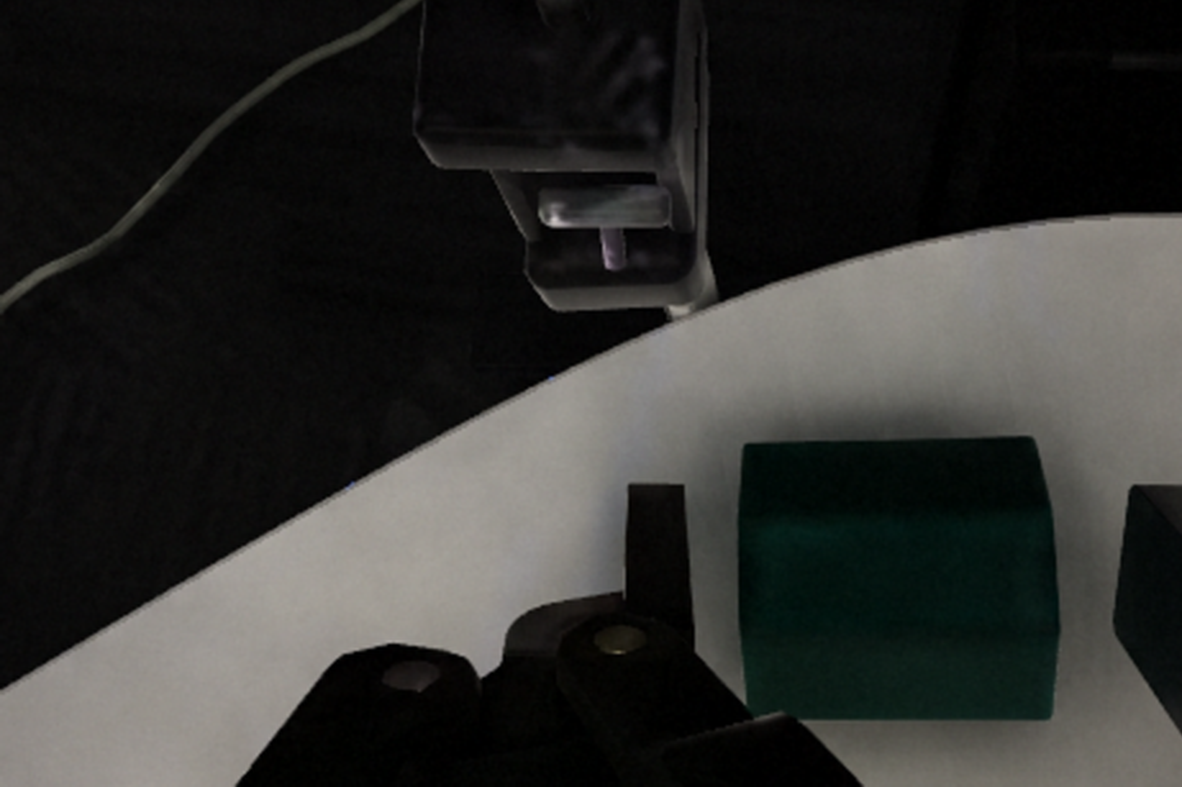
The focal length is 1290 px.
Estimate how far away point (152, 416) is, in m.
0.976
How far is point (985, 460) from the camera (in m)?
0.172
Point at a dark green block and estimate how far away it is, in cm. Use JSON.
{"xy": [873, 526], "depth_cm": 16.5}
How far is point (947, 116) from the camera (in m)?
0.464
